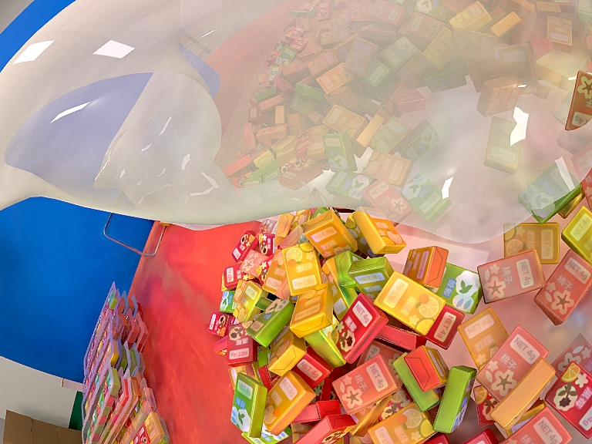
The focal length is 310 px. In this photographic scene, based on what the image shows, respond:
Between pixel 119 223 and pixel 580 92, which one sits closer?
pixel 580 92

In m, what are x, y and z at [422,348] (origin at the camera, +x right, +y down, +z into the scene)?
(0.045, 0.046, 0.098)

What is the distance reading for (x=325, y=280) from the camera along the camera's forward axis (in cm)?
14.8

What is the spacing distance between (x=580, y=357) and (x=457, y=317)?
56 millimetres

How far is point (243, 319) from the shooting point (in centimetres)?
17.6

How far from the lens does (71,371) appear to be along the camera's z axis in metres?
0.325

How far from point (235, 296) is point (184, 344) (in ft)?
0.319

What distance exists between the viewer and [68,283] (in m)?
0.342

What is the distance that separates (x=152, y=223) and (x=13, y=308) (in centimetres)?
25.6

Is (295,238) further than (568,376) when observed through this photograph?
Yes

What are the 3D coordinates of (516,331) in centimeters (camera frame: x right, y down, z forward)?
(7.9, 3.9, 8.5)

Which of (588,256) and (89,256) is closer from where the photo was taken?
(588,256)

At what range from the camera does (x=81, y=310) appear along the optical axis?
0.352 m

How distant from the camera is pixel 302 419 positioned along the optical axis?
0.362 ft

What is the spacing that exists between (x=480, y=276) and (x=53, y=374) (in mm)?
503

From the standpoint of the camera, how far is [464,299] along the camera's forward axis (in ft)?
0.368

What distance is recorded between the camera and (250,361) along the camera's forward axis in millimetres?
147
